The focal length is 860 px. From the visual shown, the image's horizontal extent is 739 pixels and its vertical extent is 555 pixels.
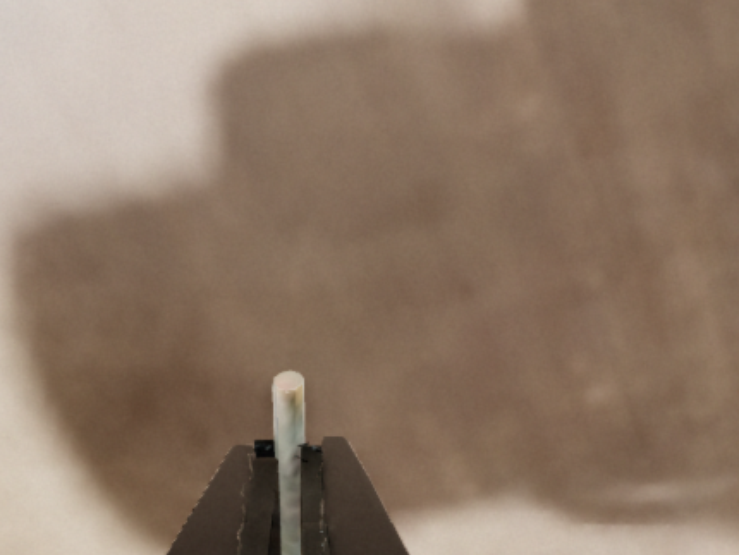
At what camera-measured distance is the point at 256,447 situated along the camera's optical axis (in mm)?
93

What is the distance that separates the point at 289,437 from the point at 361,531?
0.018m

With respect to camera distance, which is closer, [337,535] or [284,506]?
[337,535]

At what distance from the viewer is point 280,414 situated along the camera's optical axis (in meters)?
0.087

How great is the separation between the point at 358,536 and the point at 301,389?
1.9 cm

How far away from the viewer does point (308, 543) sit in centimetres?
7.0

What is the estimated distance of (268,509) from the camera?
7.9 cm

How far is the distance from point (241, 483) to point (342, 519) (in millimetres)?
14

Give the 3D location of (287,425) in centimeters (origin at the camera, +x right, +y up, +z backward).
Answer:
(-0.8, -1.5, -8.8)

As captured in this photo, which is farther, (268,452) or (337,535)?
(268,452)

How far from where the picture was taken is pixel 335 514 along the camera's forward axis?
2.99 inches

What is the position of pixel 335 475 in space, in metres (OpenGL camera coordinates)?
(-0.003, -0.020, -0.085)

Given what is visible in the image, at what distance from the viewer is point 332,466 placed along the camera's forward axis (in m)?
0.087

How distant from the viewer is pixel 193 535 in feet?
0.241

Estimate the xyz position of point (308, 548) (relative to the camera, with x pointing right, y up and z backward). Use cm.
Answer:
(-0.5, -2.2, -6.9)

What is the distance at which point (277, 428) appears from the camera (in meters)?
0.089

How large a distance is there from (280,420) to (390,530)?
0.064ft

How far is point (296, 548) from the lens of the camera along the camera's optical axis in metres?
0.096

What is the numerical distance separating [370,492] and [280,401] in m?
0.013
